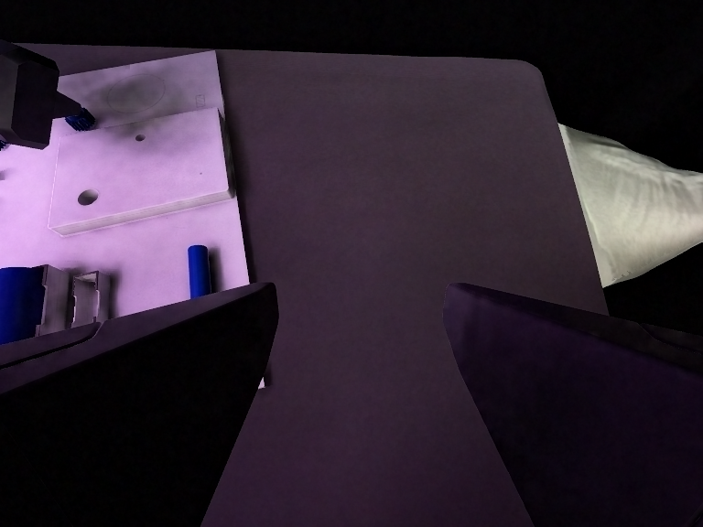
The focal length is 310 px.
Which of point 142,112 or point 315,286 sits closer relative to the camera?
point 315,286

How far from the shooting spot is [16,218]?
0.28 metres

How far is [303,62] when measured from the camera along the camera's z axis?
368 millimetres

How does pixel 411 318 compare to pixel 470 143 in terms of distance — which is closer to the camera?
pixel 411 318

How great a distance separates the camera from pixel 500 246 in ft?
0.89

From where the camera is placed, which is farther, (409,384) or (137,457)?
(409,384)

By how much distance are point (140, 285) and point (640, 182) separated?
76.4 centimetres

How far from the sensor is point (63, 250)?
26.4 cm

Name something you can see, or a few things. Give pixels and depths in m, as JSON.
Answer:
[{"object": "blue rod", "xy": [197, 286], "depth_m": 0.235}]

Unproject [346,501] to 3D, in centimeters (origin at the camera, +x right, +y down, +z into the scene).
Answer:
(-0.3, 15.3, 20.0)

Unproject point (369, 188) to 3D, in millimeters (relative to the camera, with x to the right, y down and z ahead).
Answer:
(17, -72, 296)

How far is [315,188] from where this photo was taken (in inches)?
11.66

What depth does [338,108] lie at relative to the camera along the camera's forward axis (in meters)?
0.34

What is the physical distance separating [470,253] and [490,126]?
15.4cm

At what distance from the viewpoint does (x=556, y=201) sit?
0.29 m

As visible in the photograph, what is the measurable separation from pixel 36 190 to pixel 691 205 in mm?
926

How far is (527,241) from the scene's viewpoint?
27.4 centimetres

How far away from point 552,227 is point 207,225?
307 millimetres
